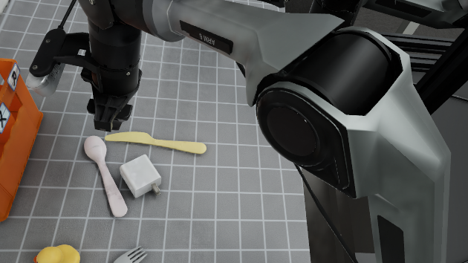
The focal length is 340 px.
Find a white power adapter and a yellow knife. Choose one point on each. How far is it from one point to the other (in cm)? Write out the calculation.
White power adapter: at (135, 179), depth: about 52.6 cm
Yellow knife: at (189, 145), depth: about 60.1 cm
Offset in the image plane: about 8.7 cm
Depth offset = 60.1 - 52.6 = 7.5 cm
Straight-line distance = sqrt(offset in the image plane^2 + depth offset^2) = sqrt(8.7^2 + 7.5^2) = 11.5 cm
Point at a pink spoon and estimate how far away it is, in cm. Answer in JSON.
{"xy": [91, 150], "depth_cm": 55.8}
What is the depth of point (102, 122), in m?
0.419
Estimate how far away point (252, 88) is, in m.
0.226
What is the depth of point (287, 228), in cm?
55.6
